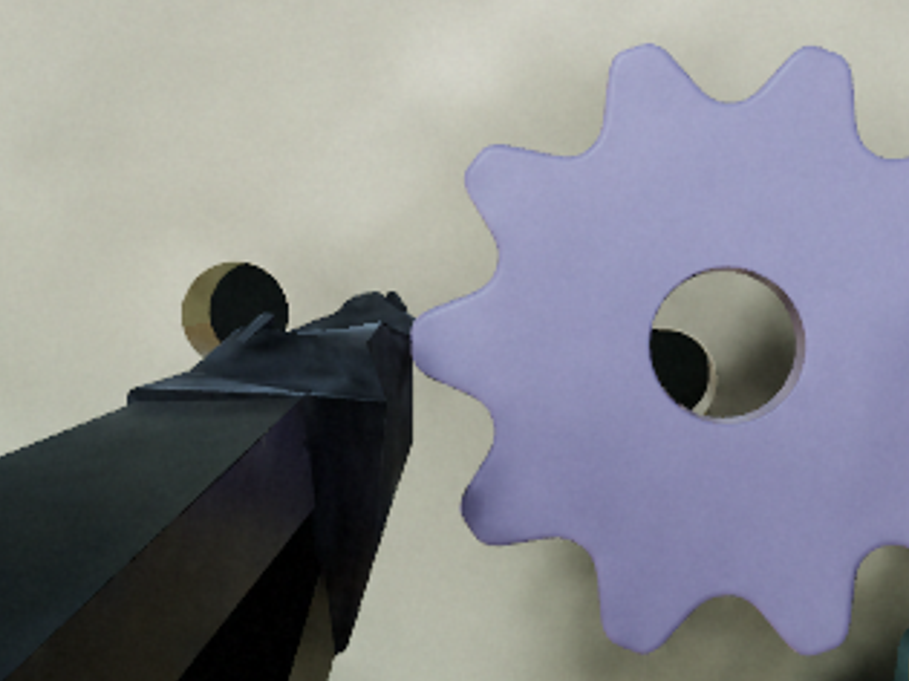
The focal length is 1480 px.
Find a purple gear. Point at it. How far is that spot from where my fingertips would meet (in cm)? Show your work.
Where the fingertips would meet: at (722, 317), depth ≈ 13.6 cm
Purple gear: at (561, 451), depth ≈ 12.6 cm
Ahead = object depth - fingertip depth = 12.6 - 13.6 = -1.0 cm
Right of the fingertips ≈ -1.4 cm
Down from the fingertips ≈ 1.1 cm
Straight-line distance = √(ahead² + right² + down²) = √((-1.0)² + (-1.4)² + 1.1²) = 2.0 cm
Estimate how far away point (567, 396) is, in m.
0.126
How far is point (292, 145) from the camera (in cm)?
17.3
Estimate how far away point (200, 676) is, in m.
0.103
